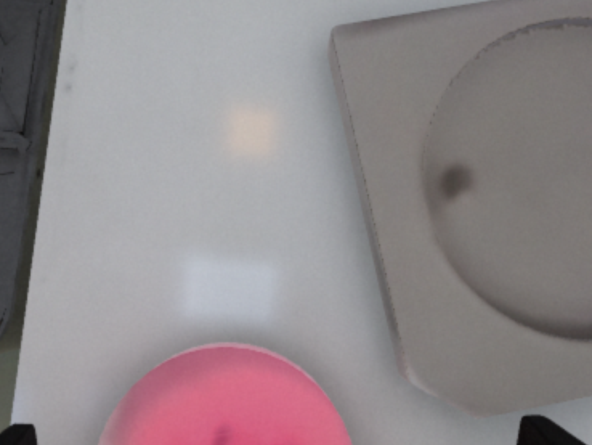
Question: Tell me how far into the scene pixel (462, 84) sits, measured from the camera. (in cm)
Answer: Estimated at 16.5 centimeters.

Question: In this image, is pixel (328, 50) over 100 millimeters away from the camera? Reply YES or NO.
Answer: YES.

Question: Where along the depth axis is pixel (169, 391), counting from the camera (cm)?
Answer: 15.3 centimeters or so.

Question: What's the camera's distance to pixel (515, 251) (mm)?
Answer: 163 millimeters.

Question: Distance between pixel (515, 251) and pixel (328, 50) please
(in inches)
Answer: Estimated: 2.2 inches.

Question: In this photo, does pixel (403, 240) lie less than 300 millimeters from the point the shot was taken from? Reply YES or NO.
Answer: YES.

